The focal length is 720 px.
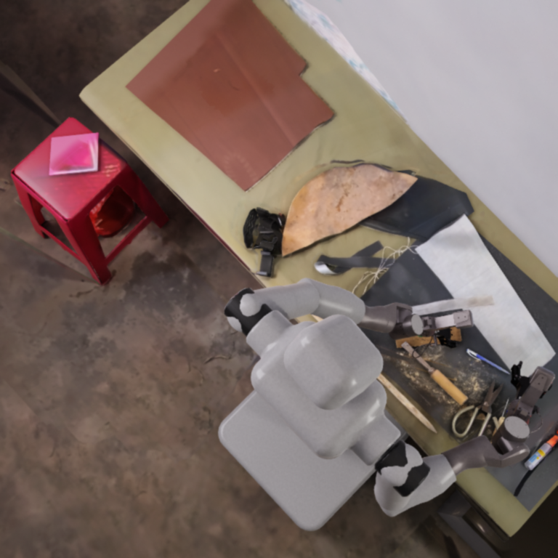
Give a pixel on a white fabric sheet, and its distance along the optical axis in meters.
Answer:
[500, 326], 2.199 meters

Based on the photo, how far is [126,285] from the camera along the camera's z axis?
2.85 m

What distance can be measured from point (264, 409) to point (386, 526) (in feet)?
2.07

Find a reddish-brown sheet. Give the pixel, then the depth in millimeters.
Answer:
[210, 70], 2471 millimeters

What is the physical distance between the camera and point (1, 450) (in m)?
2.68

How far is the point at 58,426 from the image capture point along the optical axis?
8.845 feet

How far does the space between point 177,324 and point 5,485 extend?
0.86 meters

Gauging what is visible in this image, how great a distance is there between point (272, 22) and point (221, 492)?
1.69 m

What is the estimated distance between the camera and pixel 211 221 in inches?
91.34

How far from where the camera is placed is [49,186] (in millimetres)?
2443

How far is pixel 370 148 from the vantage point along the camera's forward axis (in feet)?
7.82

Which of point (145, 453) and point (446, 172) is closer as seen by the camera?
point (446, 172)

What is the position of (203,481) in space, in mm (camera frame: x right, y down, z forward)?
(-278, 740, 2628)

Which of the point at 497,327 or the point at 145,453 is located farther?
the point at 145,453

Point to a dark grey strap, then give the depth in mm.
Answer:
[358, 257], 2280 mm

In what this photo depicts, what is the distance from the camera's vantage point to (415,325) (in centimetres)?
197.9

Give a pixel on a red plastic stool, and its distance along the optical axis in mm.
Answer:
[68,198], 2429 mm

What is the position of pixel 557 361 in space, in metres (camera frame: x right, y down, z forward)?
(0.838, 0.248, 2.162)

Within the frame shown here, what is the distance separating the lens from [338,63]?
2.46 meters

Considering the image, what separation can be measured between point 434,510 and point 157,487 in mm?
1008
